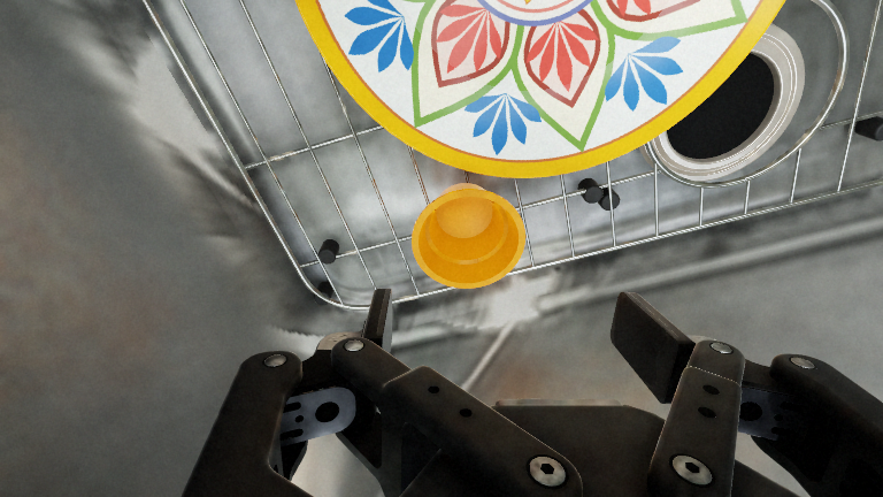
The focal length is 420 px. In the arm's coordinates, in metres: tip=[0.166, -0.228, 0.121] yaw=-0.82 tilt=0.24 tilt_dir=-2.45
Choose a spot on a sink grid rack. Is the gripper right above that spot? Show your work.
Sink grid rack: pixel (874, 131)
Where the gripper would land: (475, 195)
Gap right in the picture ≈ 0.281 m
Gap up in the picture ≈ 0.037 m
Picture right, in the arm's axes = (cos(yaw), sin(yaw)) = (cos(-0.82), sin(-0.82)) = (0.682, -0.731)
Picture up, in the arm's axes = (-sin(yaw), cos(yaw)) = (0.731, 0.682)
Move = gap right × picture right + gap up × picture up = 0.281 × (0.682, -0.731) + 0.037 × (0.731, 0.682) = (0.219, -0.180) m
Target = tip + move = (0.166, -0.228) + (0.219, -0.180) = (0.385, -0.408) m
Length of the move = √(0.219² + (-0.180)²) = 0.283 m
Lined up (within 0.02 m)? 0.283 ≥ 0.02, so no
